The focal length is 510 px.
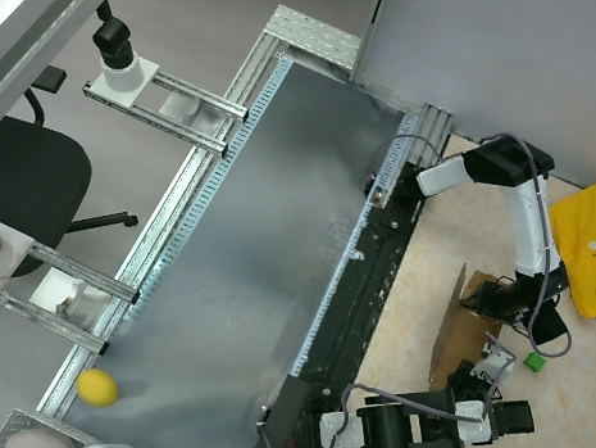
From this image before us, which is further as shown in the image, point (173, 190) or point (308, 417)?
point (173, 190)

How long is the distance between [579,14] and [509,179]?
0.467m

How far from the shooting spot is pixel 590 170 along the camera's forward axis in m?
1.407

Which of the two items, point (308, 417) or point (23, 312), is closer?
point (308, 417)

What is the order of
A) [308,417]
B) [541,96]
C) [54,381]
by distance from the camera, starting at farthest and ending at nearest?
[541,96]
[54,381]
[308,417]

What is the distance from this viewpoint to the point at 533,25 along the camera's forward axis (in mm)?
1118

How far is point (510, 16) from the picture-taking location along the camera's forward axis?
1123 millimetres

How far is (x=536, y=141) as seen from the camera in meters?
1.407

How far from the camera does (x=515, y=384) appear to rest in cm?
116.2

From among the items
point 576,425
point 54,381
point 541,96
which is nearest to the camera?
point 54,381

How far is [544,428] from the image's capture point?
1.131 meters

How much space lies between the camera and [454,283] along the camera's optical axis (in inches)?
48.90

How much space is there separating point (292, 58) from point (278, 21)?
5.42 inches

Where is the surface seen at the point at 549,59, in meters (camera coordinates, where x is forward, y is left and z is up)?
(1.174, -0.578, 0.377)

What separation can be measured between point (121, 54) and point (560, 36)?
996 mm

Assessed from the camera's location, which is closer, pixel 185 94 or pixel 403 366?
pixel 403 366

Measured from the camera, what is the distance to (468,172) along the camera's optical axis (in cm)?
95.2

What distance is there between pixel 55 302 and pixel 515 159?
0.987m

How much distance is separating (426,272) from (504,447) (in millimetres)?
412

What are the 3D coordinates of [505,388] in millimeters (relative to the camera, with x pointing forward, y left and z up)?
(1156, -470, -371)

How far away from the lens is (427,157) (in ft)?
4.515

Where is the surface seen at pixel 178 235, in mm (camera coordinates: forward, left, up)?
(1220, 285, -28)

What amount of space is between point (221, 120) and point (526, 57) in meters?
0.760
